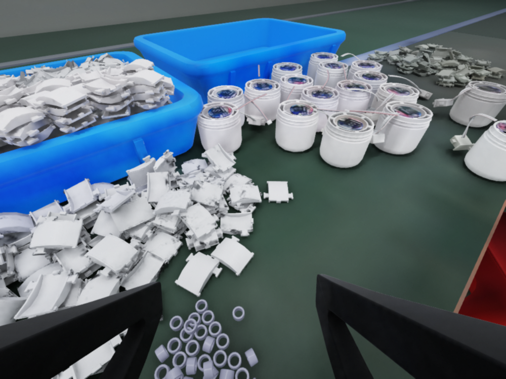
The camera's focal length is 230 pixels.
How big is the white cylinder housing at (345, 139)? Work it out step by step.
Real span ≈ 7.0 cm
Edge pixels: (337, 167), (354, 112)
Apparent span = √((354 - 337)² + (167 - 112)²) = 58 px
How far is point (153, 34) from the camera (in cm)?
48.9
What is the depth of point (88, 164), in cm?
21.7
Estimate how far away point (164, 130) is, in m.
0.241
